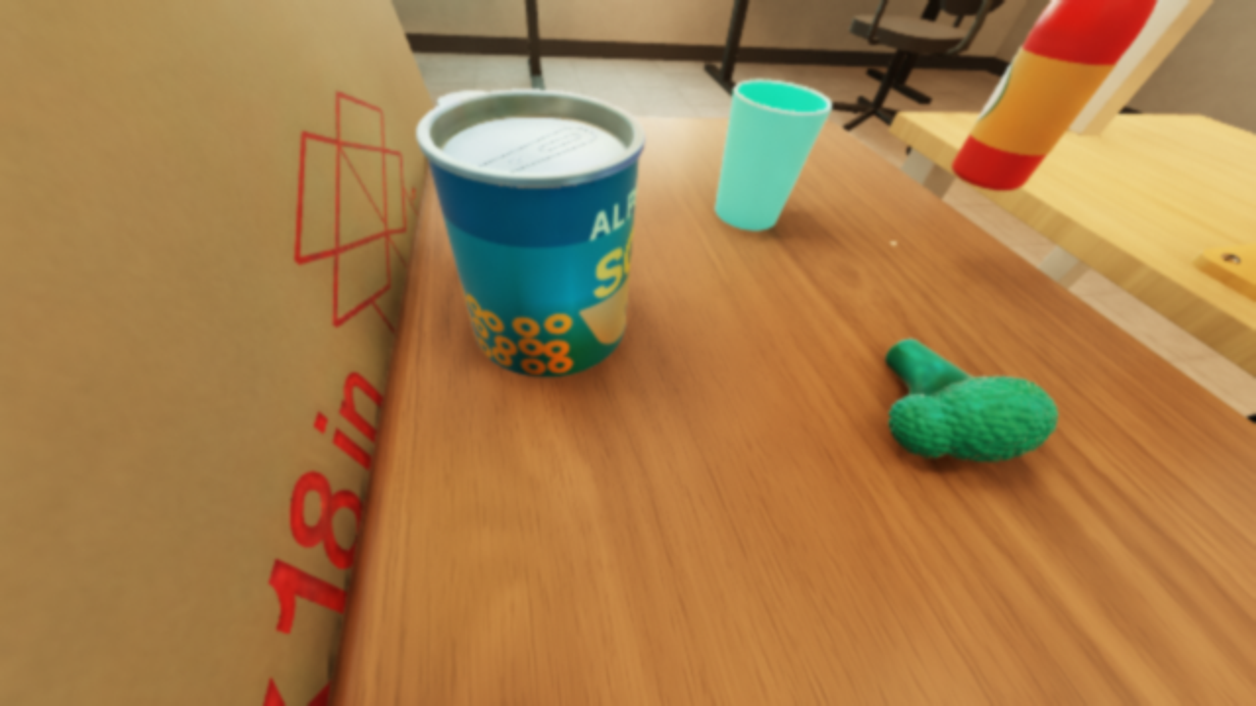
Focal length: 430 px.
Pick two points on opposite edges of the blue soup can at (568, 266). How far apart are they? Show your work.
Physical size ≈ 5.7 cm
Edges: (457, 268), (629, 266)
Apparent size = sqrt((629 - 457)^2 + (268 - 266)^2) = 172 px
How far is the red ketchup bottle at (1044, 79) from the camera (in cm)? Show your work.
Physical size ≈ 3.4 cm
Edges: (1012, 58), (1085, 107)
Apparent size = sqrt((1085 - 1012)^2 + (107 - 58)^2) = 88 px
Depth = focal length * physical size / apparent size = 430 * 3.4 / 88 = 16.6 cm
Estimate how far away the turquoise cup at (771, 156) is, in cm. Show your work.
Physical size ≈ 4.1 cm
Edges: (724, 148), (804, 162)
Apparent size = sqrt((804 - 724)^2 + (162 - 148)^2) = 81 px
Depth = focal length * physical size / apparent size = 430 * 4.1 / 81 = 21.8 cm
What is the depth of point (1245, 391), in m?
1.201
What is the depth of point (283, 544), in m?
0.101
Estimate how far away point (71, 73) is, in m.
0.079
